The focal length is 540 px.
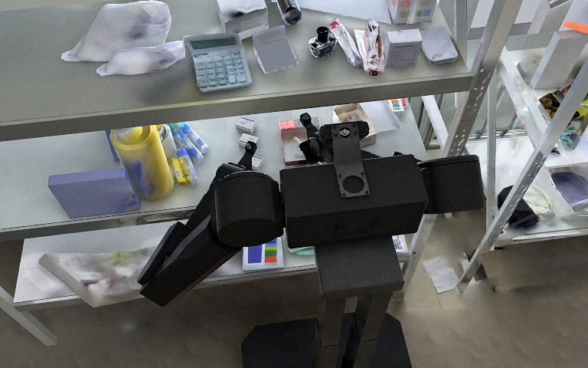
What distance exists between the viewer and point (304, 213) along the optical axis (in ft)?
3.129

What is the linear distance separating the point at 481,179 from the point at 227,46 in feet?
2.153

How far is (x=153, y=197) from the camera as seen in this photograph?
1.544 m

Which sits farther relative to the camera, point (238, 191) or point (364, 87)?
point (364, 87)

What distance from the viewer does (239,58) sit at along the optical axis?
125.8cm

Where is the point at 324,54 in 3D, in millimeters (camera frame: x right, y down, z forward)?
(73, -309, 1284)

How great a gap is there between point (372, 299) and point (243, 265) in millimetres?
942

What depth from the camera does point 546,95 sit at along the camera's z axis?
1.707m

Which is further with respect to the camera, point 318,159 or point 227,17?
point 318,159

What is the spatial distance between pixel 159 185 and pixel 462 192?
34.12 inches

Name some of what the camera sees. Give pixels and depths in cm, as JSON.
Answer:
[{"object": "translucent plastic bag", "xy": [117, 63], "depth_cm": 124.4}, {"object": "flat blue-purple box", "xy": [85, 192], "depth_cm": 144.1}, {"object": "ink bottle", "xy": [321, 47], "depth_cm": 125.7}, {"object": "light blue calculator", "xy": [218, 63], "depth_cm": 125.1}]

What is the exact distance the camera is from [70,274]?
1.869 m

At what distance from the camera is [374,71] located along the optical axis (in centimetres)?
124.2

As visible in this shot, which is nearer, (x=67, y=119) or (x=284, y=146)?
(x=67, y=119)

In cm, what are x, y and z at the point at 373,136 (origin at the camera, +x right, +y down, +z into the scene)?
(24.3, -14.7, 164.2)

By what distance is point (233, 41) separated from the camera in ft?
4.187

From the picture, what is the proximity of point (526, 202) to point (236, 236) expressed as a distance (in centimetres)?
141.1

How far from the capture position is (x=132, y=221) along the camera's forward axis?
1.559 m
